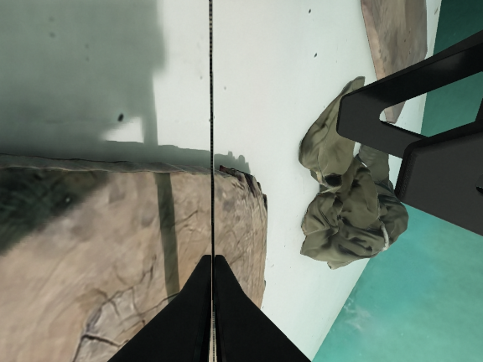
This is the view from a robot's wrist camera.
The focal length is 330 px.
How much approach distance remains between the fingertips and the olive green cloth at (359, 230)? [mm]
253mm.
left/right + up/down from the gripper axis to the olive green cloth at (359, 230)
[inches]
Right 7.3in and down 6.6in.
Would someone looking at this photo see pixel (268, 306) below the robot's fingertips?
Yes.
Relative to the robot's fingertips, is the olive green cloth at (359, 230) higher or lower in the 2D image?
Higher.
